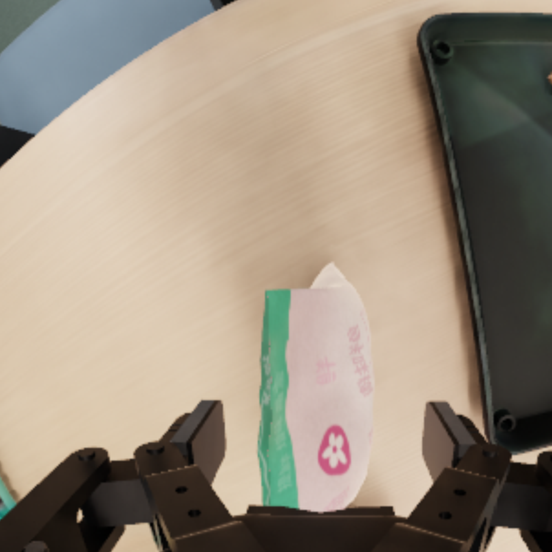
> Is the camera more than 110 millimetres away from the spot at pixel (390, 256)?
yes
> Is the camera more than 500 millimetres away from the spot at pixel (8, 426)?
no
> Is the camera more than 200 millimetres away from the spot at pixel (348, 465)?
no
> Is the camera more than 120 millimetres away from the spot at pixel (291, 110)?
yes
